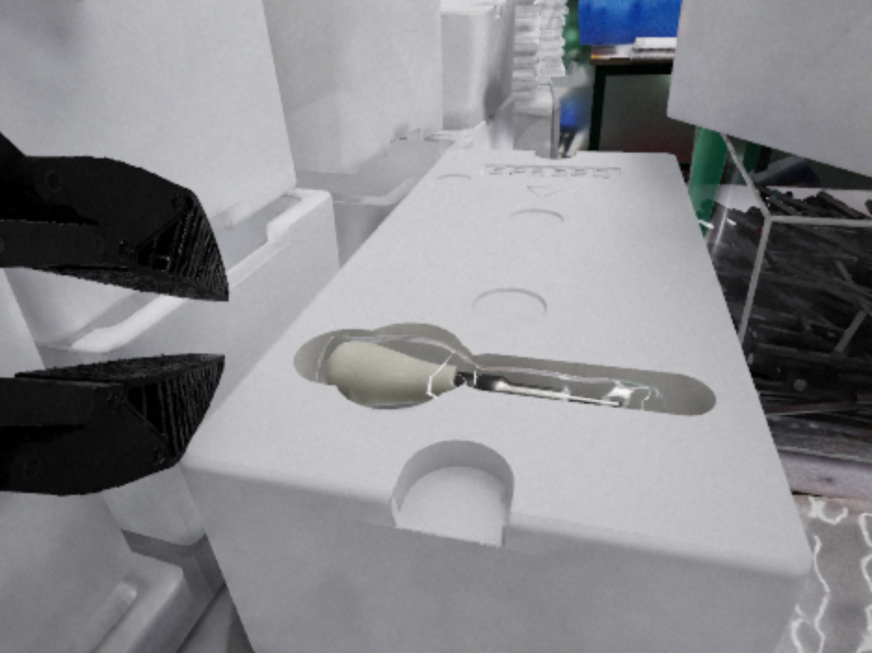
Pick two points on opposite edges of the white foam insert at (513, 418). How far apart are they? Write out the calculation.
Physical span ≈ 16.4 cm
Edge pixels: (265, 352), (790, 492)
Span in the image = √((790 - 265)² + (492 - 352)²) = 543 px
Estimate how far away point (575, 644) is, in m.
0.151
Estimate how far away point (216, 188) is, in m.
0.244
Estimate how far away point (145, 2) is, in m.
0.198
